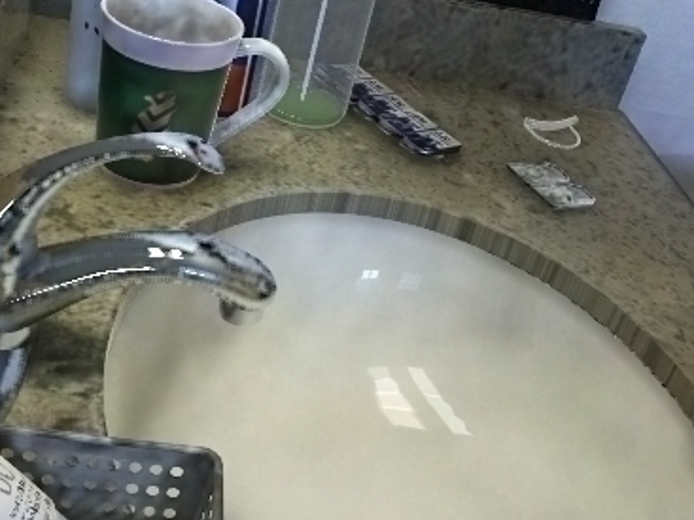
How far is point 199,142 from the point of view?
1.520 feet

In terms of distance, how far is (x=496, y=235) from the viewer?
0.732 meters

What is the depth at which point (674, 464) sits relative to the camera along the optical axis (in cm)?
63.8

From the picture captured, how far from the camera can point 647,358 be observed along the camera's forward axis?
2.186 ft

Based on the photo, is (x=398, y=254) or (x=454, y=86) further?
(x=454, y=86)

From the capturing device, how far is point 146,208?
25.49 inches

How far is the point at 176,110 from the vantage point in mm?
632

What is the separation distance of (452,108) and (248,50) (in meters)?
0.287

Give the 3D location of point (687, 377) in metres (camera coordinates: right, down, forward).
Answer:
(0.202, 0.069, 0.636)

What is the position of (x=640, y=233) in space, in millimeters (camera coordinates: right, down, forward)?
(216, -20, 781)

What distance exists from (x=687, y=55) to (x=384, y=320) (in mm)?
428

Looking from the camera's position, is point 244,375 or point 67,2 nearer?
point 244,375

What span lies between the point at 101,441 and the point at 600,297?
1.311ft

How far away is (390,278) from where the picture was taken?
762mm

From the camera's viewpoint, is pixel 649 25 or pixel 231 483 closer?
pixel 231 483

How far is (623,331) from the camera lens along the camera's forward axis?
0.682m

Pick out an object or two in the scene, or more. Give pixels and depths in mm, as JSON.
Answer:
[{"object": "mug", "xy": [167, 61], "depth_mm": 609}, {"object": "black comb", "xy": [537, 0], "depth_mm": 916}]

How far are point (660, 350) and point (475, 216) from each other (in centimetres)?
16.0
